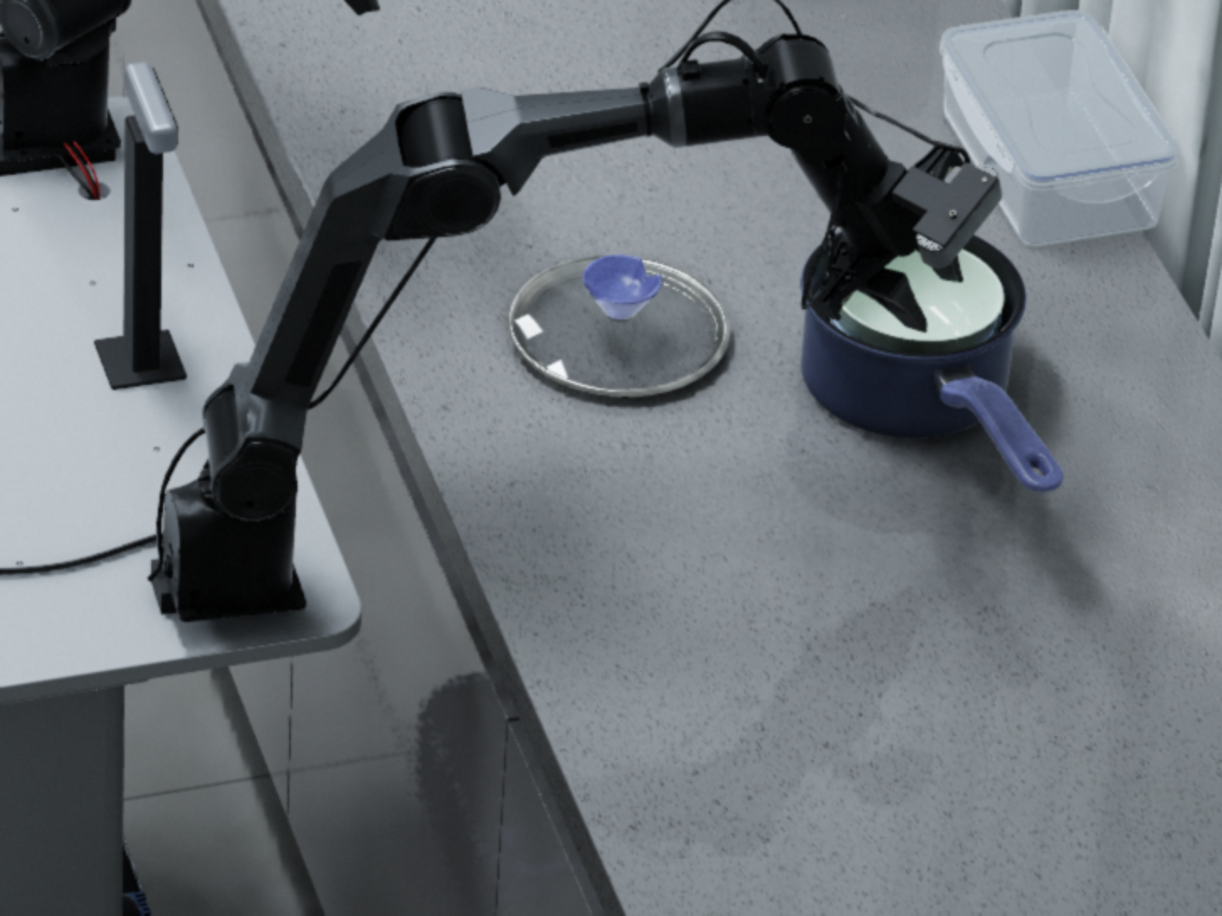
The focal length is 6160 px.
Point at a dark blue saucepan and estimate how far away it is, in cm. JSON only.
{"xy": [837, 375], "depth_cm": 458.7}
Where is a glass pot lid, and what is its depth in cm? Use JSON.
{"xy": [552, 316], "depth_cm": 465.0}
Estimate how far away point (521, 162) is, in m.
4.31
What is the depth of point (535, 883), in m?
4.50
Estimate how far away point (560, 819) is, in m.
4.43
